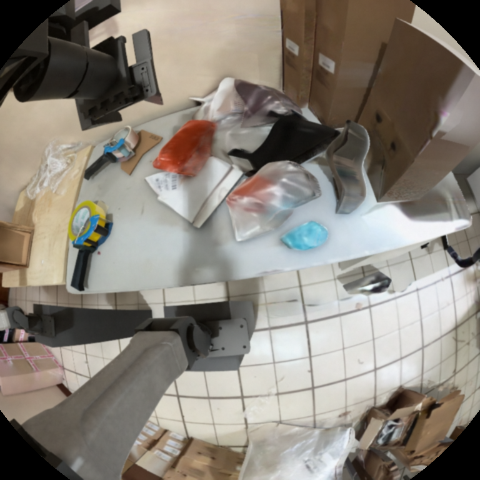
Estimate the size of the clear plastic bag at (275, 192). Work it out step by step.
Actual span ≈ 18.4 cm
Edge pixels: (232, 221), (309, 171)
Apparent span = √((309 - 232)² + (221 - 171)²) = 92 px
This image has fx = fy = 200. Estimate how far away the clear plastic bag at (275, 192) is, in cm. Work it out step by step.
Distance from the camera = focal length × actual span / apparent span = 200 × 18.4 / 92 = 40.0 cm
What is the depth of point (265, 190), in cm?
35.8
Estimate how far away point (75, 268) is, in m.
0.40
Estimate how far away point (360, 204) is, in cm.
39.0
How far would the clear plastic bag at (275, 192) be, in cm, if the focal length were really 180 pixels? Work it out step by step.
Distance from the camera = focal length × actual span / apparent span = 180 × 18.4 / 92 = 36.0 cm
